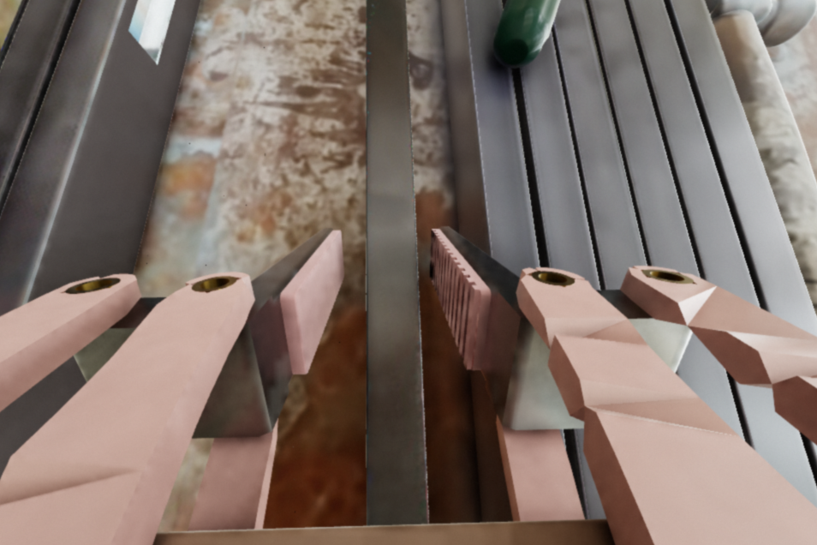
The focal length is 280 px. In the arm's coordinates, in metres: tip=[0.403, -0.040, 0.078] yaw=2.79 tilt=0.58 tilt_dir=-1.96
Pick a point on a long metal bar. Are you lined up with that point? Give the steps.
Long metal bar: at (575, 25)
Spot straight below the gripper: (385, 265)
Offset right in the picture ≈ 0.090 m
Offset up in the picture ≈ 0.109 m
Picture right, in the arm's axes = (cos(yaw), sin(yaw)) = (cos(2.79), sin(2.79)) = (-0.939, 0.344)
Picture up, in the arm's axes = (-sin(yaw), cos(yaw)) = (-0.344, -0.939)
Move = offset right × picture right + offset up × picture up = 0.090 × (-0.939, 0.344) + 0.109 × (-0.344, -0.939) = (-0.122, -0.071) m
Target = tip + move = (0.403, -0.040) + (-0.122, -0.071) = (0.281, -0.111) m
Distance to move = √((-0.122)² + (-0.071)²) = 0.141 m
Lined up (within 0.02 m)? 0.141 ≥ 0.02, so no
